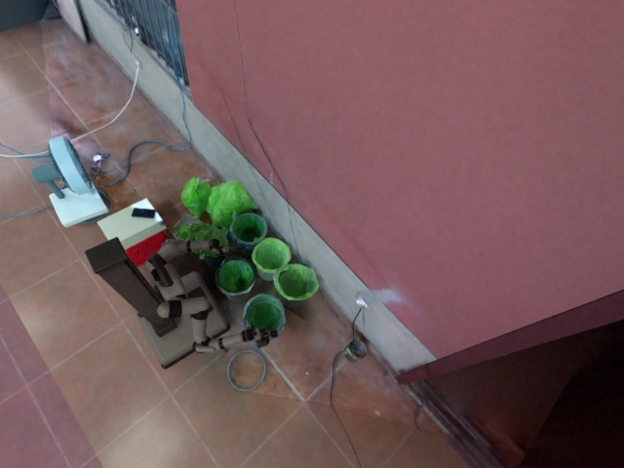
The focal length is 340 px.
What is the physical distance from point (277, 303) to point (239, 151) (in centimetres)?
108.9

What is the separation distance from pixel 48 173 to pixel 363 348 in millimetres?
2455

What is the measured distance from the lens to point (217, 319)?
2.289 metres

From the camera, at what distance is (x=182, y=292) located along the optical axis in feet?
5.940

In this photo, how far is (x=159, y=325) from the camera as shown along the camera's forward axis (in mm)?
2088

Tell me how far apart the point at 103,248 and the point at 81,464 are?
4.938ft

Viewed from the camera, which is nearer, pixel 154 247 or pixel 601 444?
pixel 601 444

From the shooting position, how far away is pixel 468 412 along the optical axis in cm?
241.1

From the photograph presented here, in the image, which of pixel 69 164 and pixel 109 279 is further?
pixel 69 164

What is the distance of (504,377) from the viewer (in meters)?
2.567

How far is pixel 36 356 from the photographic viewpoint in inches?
86.57

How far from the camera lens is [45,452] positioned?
6.477 feet

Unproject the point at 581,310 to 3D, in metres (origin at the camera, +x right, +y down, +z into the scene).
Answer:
(0.857, 0.243, 1.087)

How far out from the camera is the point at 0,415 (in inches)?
79.78

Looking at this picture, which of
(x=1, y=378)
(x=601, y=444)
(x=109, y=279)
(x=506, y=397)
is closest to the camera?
(x=109, y=279)

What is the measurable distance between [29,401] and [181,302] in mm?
1264

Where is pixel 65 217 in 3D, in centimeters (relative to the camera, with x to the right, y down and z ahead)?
(-177.9, -11.6, 247.1)
